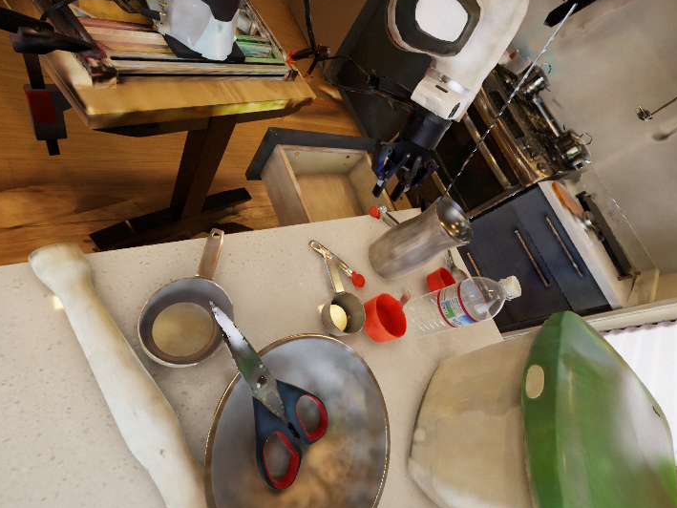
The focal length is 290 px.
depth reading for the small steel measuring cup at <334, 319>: 43.4 cm.
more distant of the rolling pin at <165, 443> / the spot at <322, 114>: The spot at <322, 114>.
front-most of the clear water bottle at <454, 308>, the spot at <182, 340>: The spot at <182, 340>.
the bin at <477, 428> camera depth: 33.9 cm.
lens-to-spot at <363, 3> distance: 191.9 cm.
